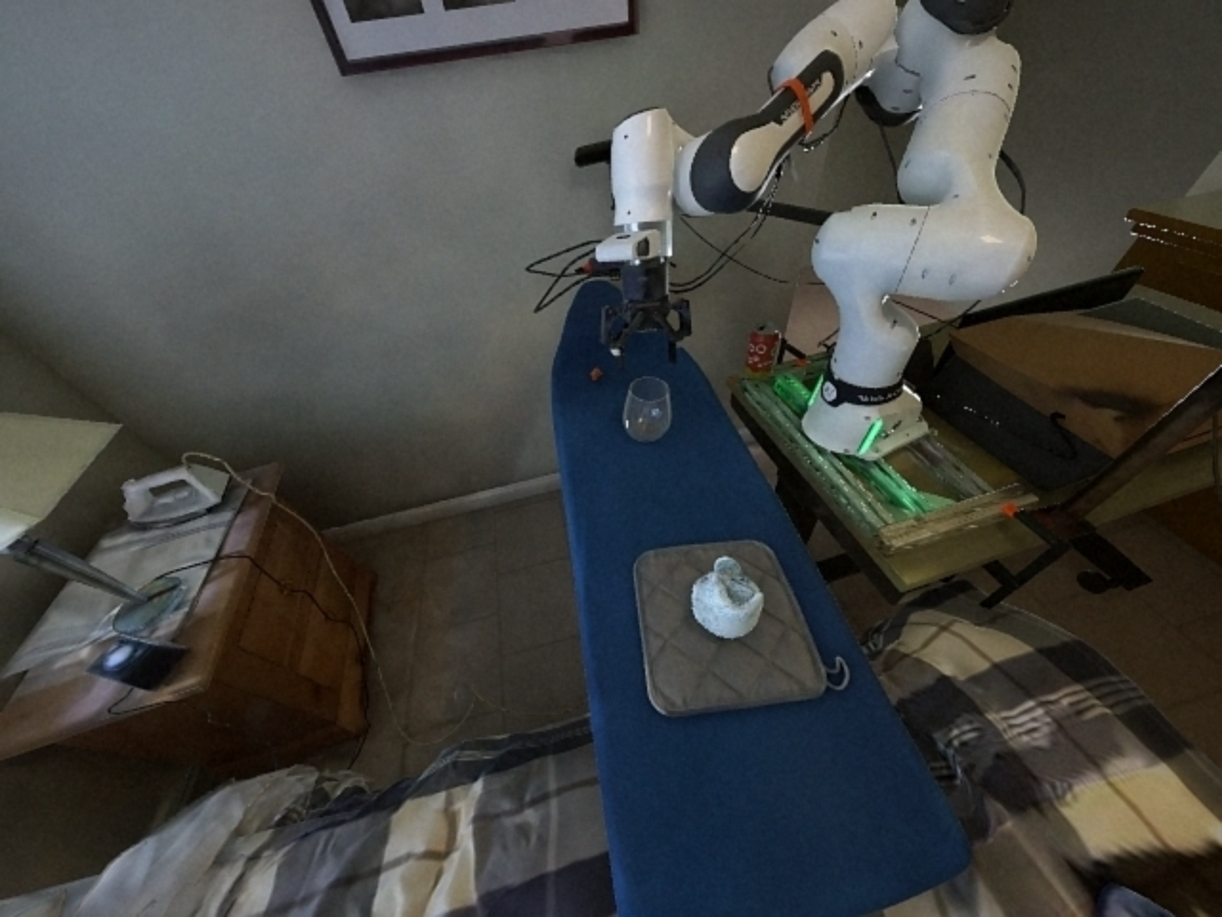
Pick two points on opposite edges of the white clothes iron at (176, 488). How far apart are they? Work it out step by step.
Real size ≈ 15.0 cm
Opposite edges: (171, 468), (186, 523)
Apparent size = √((186 - 171)² + (523 - 468)²) = 57 px
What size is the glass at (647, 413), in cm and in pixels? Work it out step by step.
Real size ≈ 11.9 cm
Opposite edges: (647, 376), (647, 441)
Apparent size = 441 - 376 = 65 px
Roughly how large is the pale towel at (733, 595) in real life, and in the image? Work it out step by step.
Real size ≈ 8.1 cm
Opposite edges: (702, 626), (750, 579)
Apparent size = √((750 - 702)² + (626 - 579)²) = 67 px
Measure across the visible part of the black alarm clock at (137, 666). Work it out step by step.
Real size ≈ 9.7 cm
Opposite edges: (132, 687), (145, 636)
Apparent size = √((145 - 132)² + (687 - 636)²) = 53 px
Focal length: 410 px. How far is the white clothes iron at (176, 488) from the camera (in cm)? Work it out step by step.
Distance = focal length × real size / apparent size = 410 × 15.0 / 57 = 107.9 cm
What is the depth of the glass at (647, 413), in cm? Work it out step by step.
Distance = focal length × real size / apparent size = 410 × 11.9 / 65 = 75.1 cm
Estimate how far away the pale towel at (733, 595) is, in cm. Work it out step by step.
Distance = focal length × real size / apparent size = 410 × 8.1 / 67 = 49.6 cm
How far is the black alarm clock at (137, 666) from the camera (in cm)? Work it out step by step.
Distance = focal length × real size / apparent size = 410 × 9.7 / 53 = 75.0 cm
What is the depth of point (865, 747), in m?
0.442
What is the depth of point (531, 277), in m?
1.235
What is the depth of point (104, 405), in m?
1.207
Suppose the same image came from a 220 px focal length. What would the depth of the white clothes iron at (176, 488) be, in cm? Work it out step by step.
Distance = focal length × real size / apparent size = 220 × 15.0 / 57 = 57.9 cm
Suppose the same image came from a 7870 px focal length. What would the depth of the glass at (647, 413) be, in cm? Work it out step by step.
Distance = focal length × real size / apparent size = 7870 × 11.9 / 65 = 1440.8 cm
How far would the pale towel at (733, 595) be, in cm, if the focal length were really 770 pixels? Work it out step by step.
Distance = focal length × real size / apparent size = 770 × 8.1 / 67 = 93.1 cm
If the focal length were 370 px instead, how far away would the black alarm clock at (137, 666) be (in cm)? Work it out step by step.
Distance = focal length × real size / apparent size = 370 × 9.7 / 53 = 67.7 cm
